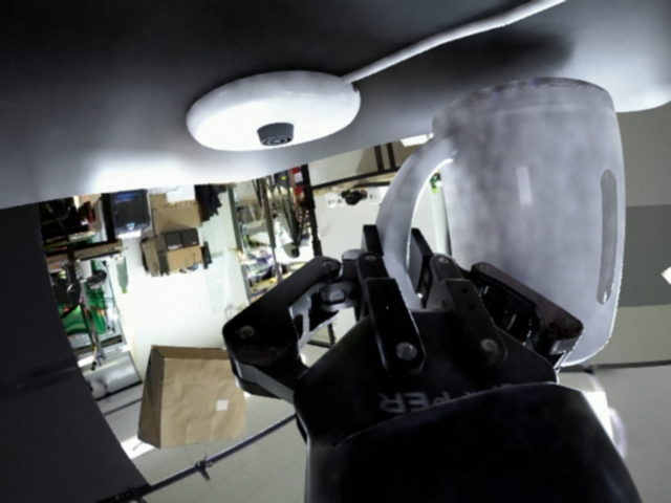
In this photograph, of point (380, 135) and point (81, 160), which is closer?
point (81, 160)

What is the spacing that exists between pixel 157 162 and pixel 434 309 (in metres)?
0.316

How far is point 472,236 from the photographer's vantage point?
153 millimetres

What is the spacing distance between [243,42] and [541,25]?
0.157 metres

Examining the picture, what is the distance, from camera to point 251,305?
0.311ft

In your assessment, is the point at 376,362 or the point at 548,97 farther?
the point at 548,97

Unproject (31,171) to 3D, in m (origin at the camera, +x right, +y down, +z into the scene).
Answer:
(-0.268, -0.071, 0.156)

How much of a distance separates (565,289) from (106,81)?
25.6 cm

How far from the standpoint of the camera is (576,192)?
10.5cm

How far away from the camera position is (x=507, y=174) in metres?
0.123

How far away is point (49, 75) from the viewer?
73mm

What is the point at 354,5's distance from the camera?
97 millimetres

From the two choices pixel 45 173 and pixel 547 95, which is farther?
pixel 45 173

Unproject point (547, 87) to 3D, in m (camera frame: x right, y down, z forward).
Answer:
(0.100, -0.077, 0.099)

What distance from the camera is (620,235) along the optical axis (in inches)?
4.24

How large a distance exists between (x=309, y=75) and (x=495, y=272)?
0.481 ft

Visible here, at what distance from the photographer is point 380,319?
8.5cm
